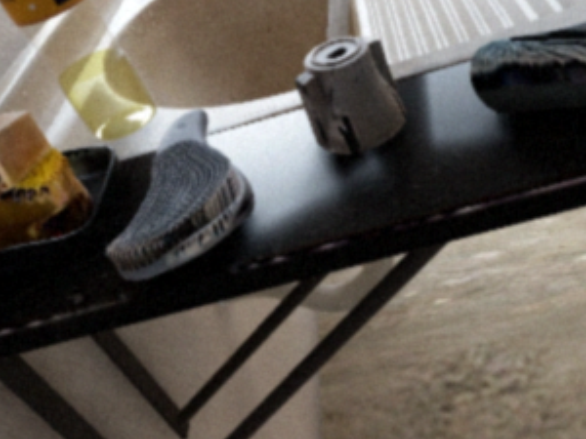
The grey brush at column 196, row 188 — depth? 369 millimeters
what depth is the spot at column 354, row 125 at 390 millimeters
Which is the far one, the clear bottle at column 83, row 75 or the spot at column 2, row 299? the clear bottle at column 83, row 75
Does the spot at column 278, row 8 lie farther from the camera than the spot at column 534, row 39? yes
How much farther into the scene does the spot at column 110, row 151 lie than the spot at column 14, row 313? 76 millimeters
From where this photo was taken, how far away is the spot at column 219, row 133? 479 millimeters
